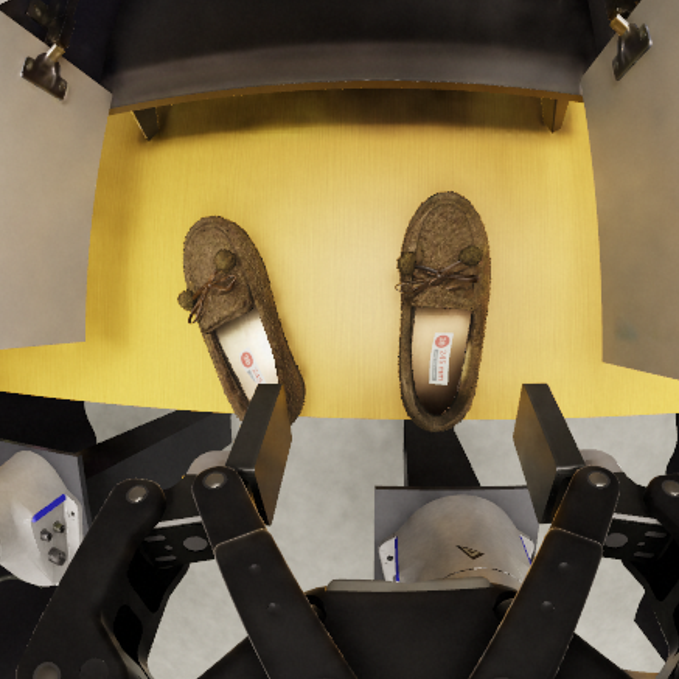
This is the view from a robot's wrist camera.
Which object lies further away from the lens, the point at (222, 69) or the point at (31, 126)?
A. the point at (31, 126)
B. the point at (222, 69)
B.
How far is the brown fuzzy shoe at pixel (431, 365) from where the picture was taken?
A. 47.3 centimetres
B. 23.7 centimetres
A.
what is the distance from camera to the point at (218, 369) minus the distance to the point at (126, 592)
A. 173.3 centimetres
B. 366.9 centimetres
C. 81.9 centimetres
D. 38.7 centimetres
D.
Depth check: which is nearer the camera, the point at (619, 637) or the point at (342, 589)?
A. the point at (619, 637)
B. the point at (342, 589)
B.
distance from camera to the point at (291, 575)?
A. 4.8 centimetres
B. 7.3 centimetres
B.
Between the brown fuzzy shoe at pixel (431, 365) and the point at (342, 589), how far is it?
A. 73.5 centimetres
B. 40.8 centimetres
B.
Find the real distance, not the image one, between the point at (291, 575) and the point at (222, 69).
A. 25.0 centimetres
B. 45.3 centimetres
B.
